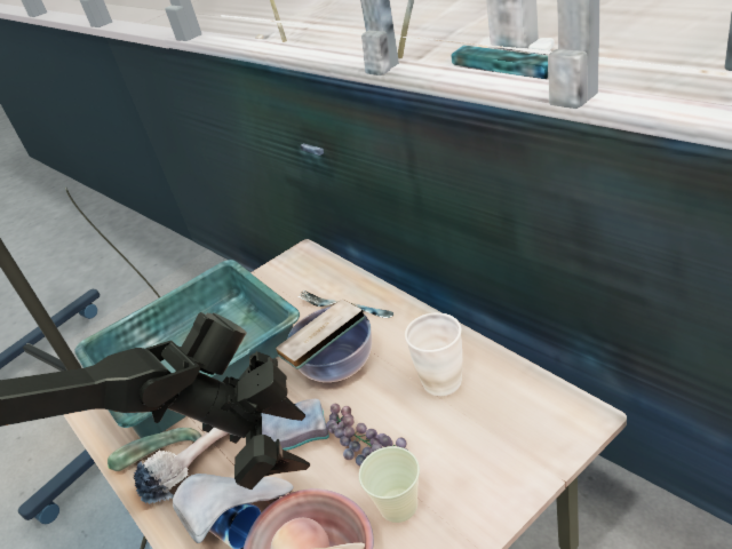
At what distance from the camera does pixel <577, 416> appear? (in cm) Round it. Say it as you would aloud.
Ninety-eight centimetres.

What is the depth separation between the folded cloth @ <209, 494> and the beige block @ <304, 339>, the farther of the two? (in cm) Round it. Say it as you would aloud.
Eighteen centimetres.

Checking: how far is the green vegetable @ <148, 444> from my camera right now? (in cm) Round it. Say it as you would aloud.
One hundred seven centimetres.

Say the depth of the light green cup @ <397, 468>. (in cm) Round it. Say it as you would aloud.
Ninety-one centimetres.

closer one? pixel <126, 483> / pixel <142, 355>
Pixel <142, 355>.

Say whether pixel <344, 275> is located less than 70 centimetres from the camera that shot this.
No.

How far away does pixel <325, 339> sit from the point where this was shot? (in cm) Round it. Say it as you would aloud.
One hundred eight centimetres.

